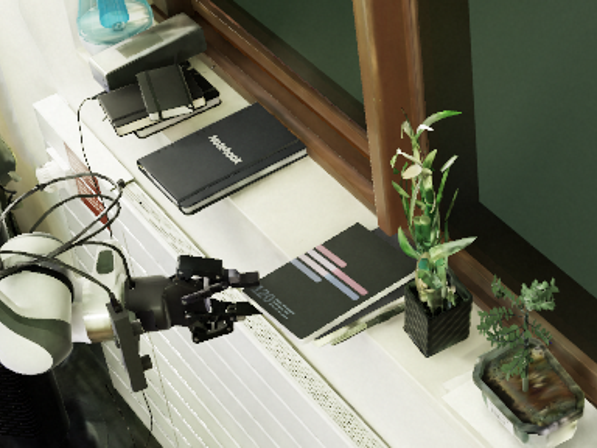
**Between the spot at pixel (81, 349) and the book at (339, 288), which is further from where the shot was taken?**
The spot at pixel (81, 349).

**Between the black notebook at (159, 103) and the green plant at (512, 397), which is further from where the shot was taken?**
The black notebook.

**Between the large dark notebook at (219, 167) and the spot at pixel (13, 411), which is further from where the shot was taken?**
The spot at pixel (13, 411).

